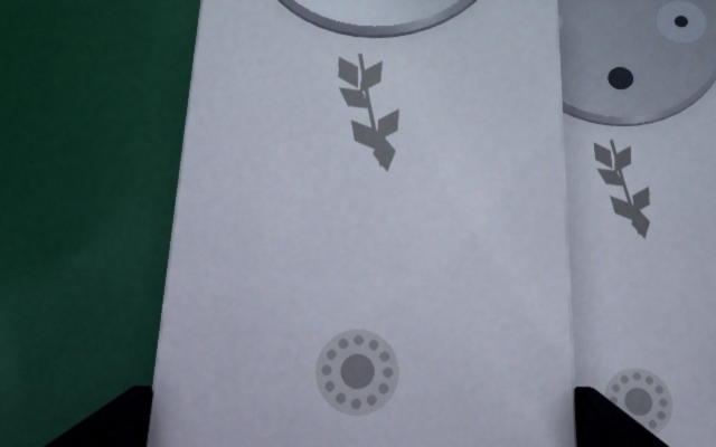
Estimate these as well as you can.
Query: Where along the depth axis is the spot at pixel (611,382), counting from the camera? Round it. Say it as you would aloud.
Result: fourteen centimetres
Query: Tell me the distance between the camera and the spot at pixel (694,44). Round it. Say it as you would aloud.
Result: sixteen centimetres
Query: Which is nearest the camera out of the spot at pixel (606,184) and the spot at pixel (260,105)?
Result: the spot at pixel (260,105)
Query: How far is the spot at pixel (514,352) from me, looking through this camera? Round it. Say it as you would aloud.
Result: eleven centimetres
